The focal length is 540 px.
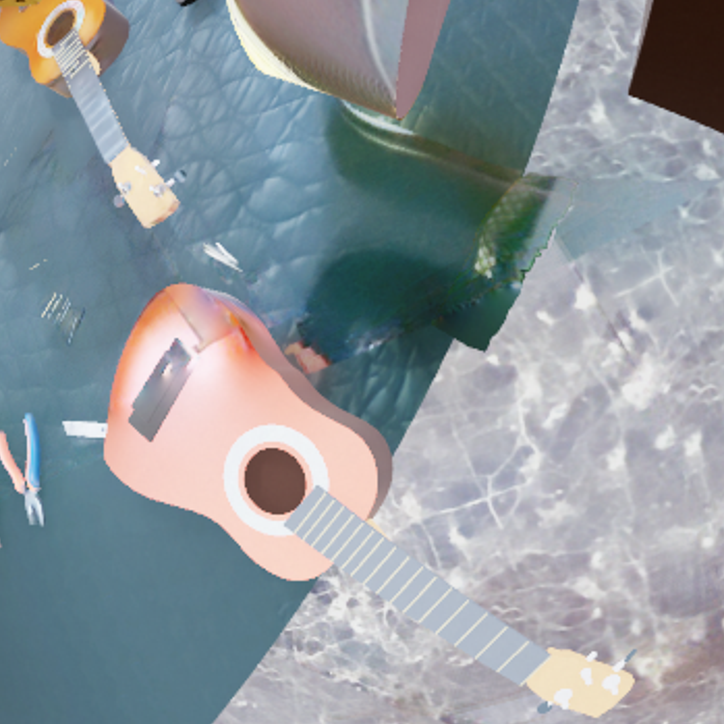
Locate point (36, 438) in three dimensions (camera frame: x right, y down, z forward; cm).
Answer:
(-41.2, 11.6, 60.8)

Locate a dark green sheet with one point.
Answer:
[465, 305]

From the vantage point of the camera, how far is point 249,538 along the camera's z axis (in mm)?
465

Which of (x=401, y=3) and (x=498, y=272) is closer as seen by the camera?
(x=401, y=3)

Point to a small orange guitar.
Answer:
[65, 65]

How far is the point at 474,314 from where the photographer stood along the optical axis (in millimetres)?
467

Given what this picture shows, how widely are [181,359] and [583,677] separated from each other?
45.9cm

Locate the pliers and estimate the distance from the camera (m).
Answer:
(34, 463), 0.604 m

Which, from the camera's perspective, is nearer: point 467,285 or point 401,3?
point 401,3

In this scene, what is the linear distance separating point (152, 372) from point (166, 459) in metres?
0.086

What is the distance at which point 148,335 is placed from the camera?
49.9 cm

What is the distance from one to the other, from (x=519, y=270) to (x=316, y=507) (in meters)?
0.262

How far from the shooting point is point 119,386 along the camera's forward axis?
509 mm

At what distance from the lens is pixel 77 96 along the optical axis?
0.537 m

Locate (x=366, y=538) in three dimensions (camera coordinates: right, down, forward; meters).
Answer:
(0.008, 0.145, 0.431)

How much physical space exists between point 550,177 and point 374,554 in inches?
13.87

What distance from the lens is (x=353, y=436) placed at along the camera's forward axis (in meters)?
0.440

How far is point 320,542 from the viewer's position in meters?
0.442

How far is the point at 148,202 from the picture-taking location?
20.35 inches
